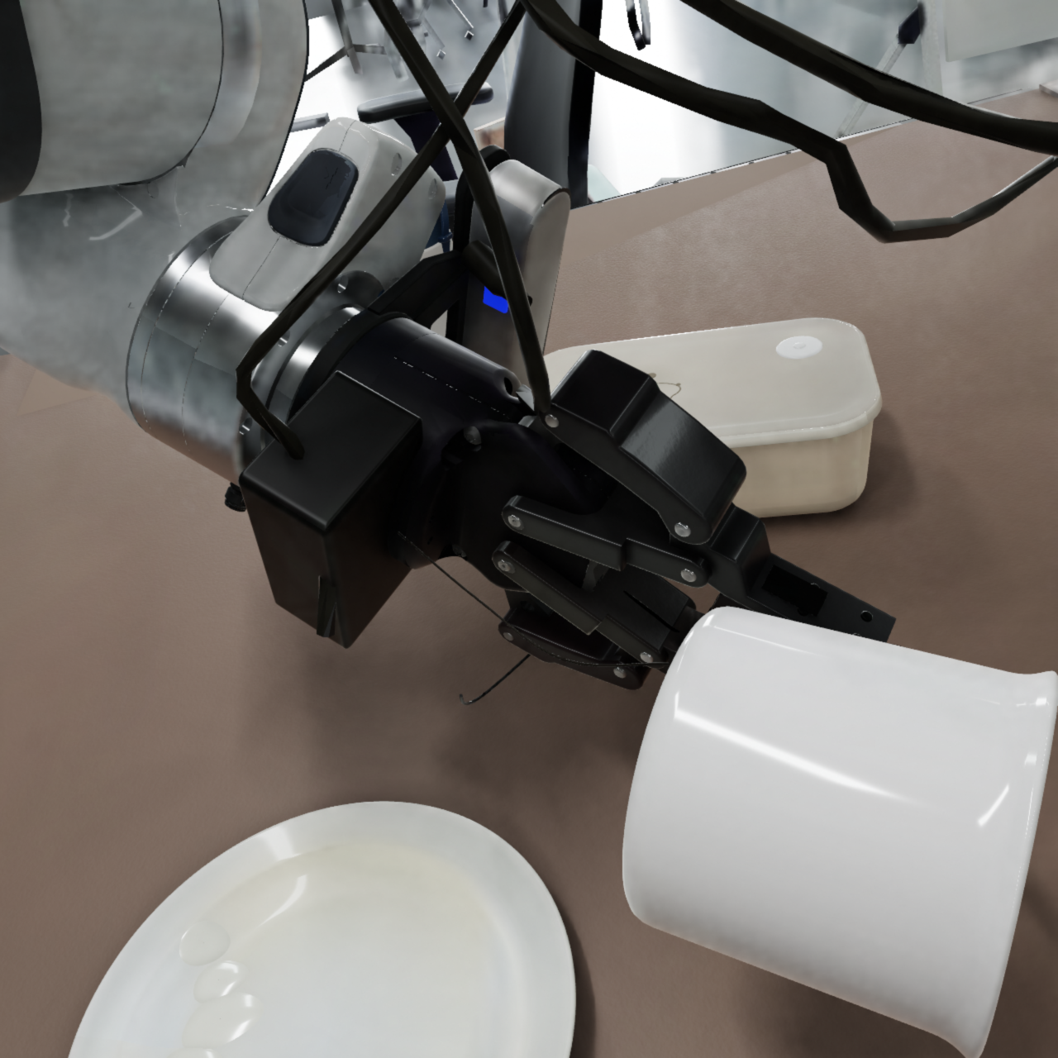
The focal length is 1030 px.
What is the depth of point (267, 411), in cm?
28.4
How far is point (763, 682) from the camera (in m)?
0.242
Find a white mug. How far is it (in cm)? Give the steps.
Position in the image: (890, 891)
Edge pixels: (631, 786), (1028, 868)
Apparent size = sqrt((1028 - 631)^2 + (868 - 786)^2) = 405 px
Physical size: about 8.4 cm
Distance from the camera = focal length * physical size / apparent size = 1030 * 8.4 / 405 = 21.4 cm
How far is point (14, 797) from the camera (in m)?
0.514
